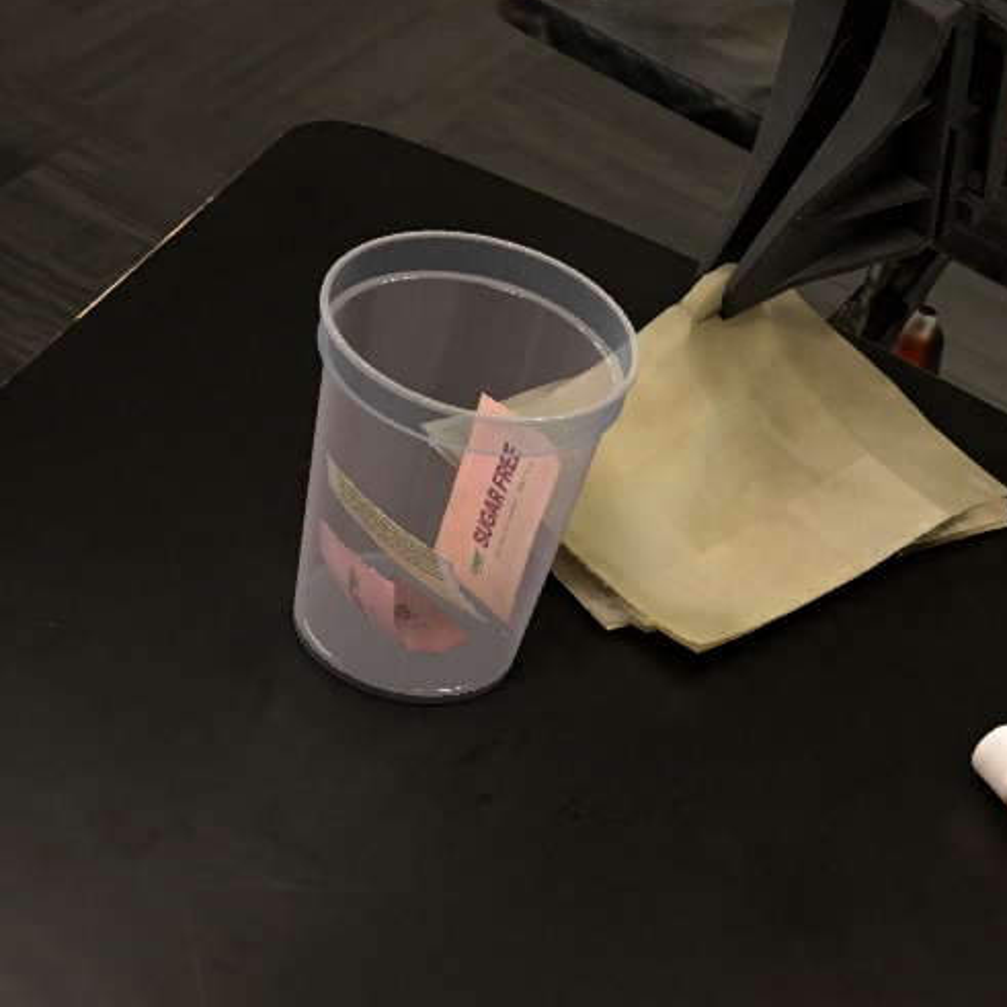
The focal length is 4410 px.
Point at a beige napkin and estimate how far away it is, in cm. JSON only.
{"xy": [739, 444], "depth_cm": 140.0}
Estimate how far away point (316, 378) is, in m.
1.40
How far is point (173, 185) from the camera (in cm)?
333.6
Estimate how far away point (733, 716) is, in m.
1.32
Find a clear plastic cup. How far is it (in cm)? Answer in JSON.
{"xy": [454, 507], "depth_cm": 123.3}
